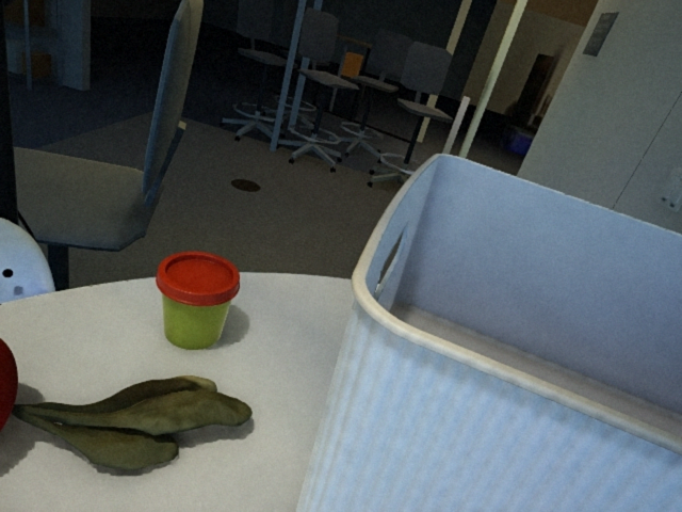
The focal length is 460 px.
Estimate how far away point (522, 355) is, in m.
0.439
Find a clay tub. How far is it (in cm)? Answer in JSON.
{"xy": [196, 336], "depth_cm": 32.8}
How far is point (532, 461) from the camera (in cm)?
15.3
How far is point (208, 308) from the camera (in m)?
0.316
